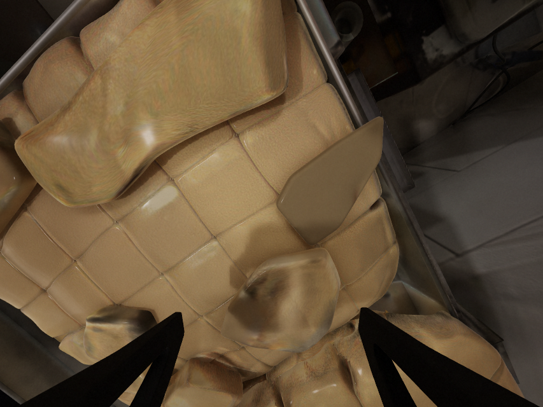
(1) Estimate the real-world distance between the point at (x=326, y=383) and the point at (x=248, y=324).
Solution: 7.2 centimeters
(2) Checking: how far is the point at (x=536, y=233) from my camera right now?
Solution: 44.4 centimeters
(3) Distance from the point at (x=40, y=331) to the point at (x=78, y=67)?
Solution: 26.7 centimeters
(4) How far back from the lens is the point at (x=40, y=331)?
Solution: 20.6 centimeters
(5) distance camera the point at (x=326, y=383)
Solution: 14.3 centimeters
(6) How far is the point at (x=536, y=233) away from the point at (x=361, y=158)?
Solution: 62.1 centimeters
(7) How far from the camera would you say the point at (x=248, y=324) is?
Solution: 13.1 centimeters
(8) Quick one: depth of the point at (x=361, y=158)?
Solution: 10.9 centimeters
